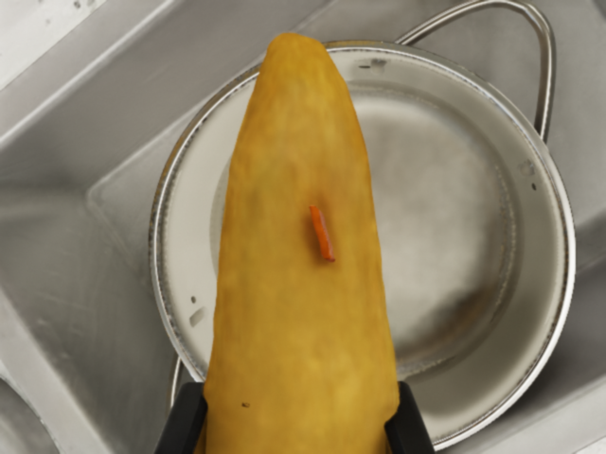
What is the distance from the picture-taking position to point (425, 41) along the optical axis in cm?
23.5

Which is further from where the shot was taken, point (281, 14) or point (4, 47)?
point (281, 14)

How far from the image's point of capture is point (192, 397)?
0.110m

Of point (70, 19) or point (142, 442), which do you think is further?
point (142, 442)

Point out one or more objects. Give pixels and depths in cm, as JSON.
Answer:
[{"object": "yellow toy carrot", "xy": [305, 265], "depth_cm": 10.2}]

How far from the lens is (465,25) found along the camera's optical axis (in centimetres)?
23.2

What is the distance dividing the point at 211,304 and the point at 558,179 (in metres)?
0.127

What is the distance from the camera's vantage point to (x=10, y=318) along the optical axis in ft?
0.659

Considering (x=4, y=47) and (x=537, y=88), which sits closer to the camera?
(x=4, y=47)

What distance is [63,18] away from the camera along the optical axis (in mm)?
189

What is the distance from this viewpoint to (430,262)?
24.2 cm

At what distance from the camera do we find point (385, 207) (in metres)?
0.243

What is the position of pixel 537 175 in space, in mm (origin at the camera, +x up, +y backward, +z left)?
(15, -185, -70)

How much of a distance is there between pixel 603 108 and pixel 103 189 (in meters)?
0.200

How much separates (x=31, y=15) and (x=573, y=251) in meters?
0.176

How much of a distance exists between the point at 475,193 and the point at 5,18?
172mm

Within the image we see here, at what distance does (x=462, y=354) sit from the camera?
0.235 meters

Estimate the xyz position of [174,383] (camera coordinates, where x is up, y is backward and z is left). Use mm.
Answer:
(-53, -209, 43)
